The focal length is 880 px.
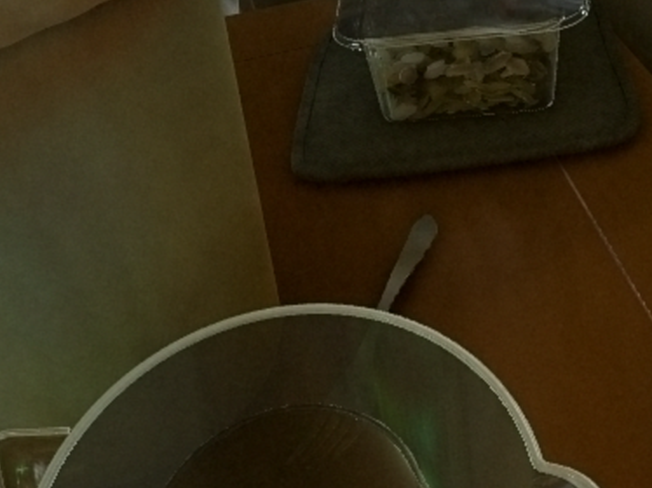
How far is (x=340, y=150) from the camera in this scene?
0.535 metres

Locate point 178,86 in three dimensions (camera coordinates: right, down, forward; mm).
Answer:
(-48, -52, 301)

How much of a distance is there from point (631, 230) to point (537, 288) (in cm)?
6.5

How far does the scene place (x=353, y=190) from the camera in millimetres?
516

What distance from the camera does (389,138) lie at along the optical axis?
0.535 meters

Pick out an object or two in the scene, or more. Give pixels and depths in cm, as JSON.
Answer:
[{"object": "clear plastic food box", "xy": [410, 88], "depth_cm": 52.2}]

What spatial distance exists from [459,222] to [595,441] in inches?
6.35

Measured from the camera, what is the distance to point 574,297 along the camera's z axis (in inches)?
16.35

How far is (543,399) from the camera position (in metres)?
0.372

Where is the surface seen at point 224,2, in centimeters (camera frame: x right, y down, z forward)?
(-19.2, -46.5, 175.1)

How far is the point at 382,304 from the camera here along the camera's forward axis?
42.2cm

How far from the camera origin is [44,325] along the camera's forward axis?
1.023ft

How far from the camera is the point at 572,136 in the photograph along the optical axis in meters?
0.506
